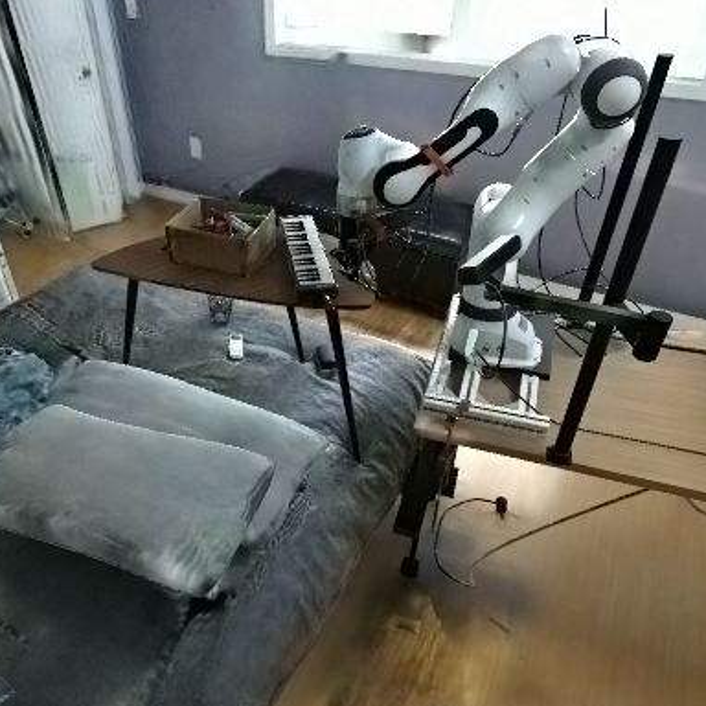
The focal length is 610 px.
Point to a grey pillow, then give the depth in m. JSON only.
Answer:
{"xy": [35, 473], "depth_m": 1.288}

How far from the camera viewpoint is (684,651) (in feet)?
6.224

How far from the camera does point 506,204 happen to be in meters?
1.354

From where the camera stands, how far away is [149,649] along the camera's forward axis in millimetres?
1260

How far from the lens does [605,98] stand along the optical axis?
116.8cm

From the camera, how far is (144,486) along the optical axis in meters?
1.241

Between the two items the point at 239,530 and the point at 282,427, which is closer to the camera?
the point at 239,530

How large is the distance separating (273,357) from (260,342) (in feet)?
0.345

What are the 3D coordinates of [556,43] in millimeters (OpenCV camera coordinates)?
(342, -549, 1181)

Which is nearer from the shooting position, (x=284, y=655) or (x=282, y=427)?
(x=284, y=655)

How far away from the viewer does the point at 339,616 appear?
1862 millimetres

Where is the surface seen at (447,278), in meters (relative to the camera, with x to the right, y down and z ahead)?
(0.400, -0.342, 2.984)

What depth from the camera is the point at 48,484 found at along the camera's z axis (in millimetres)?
1262

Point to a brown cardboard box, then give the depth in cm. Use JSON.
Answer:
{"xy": [260, 245], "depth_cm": 157.6}

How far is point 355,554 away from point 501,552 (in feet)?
2.303

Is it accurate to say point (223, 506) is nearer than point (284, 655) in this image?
Yes

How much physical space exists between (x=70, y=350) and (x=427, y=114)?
2.043 m

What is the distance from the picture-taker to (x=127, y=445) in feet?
4.373

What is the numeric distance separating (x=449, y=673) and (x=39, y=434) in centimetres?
129.4
